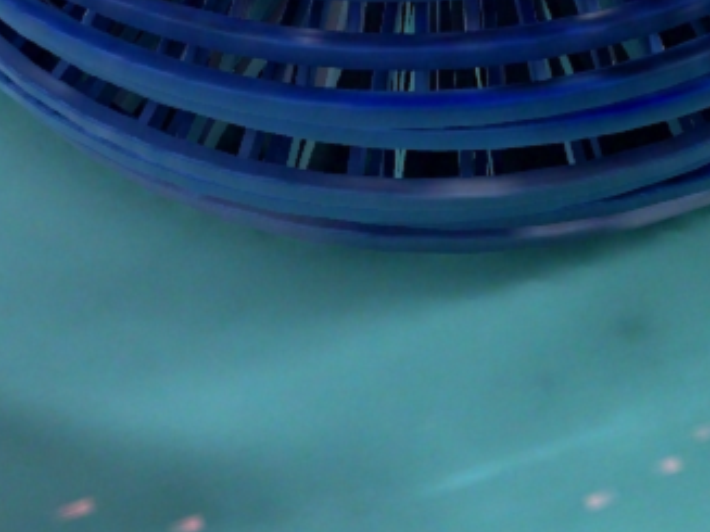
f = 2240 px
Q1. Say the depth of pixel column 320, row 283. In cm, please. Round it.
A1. 25 cm

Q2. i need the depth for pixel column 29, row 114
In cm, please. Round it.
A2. 27 cm

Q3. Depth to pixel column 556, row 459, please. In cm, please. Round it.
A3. 24 cm

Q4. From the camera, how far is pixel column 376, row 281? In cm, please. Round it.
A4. 25 cm

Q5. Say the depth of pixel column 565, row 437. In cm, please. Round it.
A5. 24 cm

